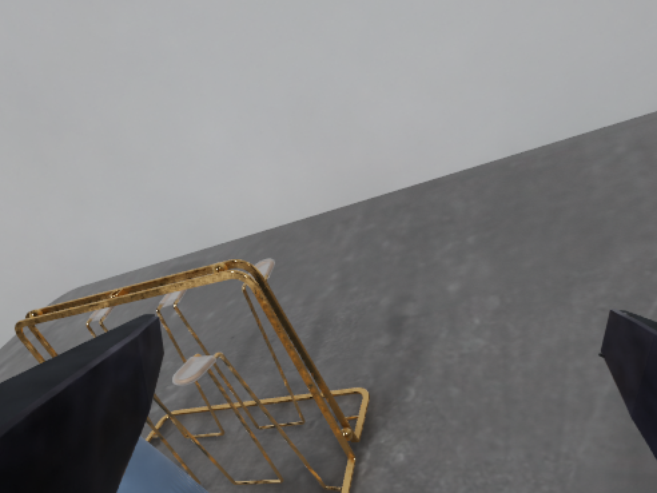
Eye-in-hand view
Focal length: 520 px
Hey, which is nearer the camera, pixel x=98, y=181 or the gold cup rack at x=279, y=322? Answer: The gold cup rack at x=279, y=322.
What's the depth of pixel x=646, y=34 in this frame? In cm, please. No need to be exact. Don't use digits. Answer: Sixty-two centimetres.
Camera-wise, pixel x=147, y=323 or pixel x=26, y=470, which is closer? Answer: Pixel x=26, y=470.
Between pixel x=62, y=205 and pixel x=469, y=147, which is at greater depth? Answer: Pixel x=62, y=205.
I'd like the distance from the camera to pixel x=456, y=226. In cm, please. No need to be exact. Don't use digits. Answer: Sixty-one centimetres.
